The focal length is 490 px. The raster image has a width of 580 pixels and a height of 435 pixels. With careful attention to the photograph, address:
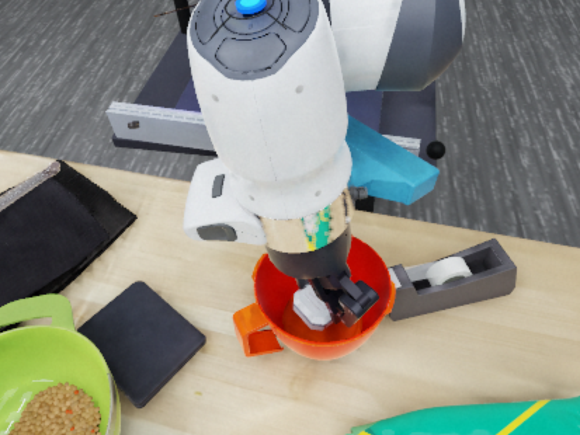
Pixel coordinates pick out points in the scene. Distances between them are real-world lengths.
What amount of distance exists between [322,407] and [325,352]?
2.60 inches

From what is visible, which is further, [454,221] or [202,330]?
[454,221]

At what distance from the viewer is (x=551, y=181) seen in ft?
6.446

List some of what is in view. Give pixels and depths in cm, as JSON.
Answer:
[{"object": "clear plastic tube", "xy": [18, 192], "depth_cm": 65.1}]

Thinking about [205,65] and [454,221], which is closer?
[205,65]

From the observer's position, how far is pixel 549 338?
1.769 feet

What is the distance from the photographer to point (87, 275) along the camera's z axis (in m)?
0.620

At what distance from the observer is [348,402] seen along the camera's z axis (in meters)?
0.510

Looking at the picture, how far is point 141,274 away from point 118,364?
12.2 cm

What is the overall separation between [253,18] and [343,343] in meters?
0.315

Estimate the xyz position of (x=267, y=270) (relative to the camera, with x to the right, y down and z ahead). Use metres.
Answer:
(-0.024, 0.056, 0.540)

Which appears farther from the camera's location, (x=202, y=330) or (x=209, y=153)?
(x=209, y=153)

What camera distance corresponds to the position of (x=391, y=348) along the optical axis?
54.2 centimetres

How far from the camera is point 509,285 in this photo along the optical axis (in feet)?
1.823

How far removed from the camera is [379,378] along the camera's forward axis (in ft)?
1.715

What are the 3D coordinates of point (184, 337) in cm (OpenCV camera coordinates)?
(-11.4, 12.9, 54.6)

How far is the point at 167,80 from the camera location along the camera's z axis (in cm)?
102.2

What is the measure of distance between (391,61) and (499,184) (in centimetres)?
182.4
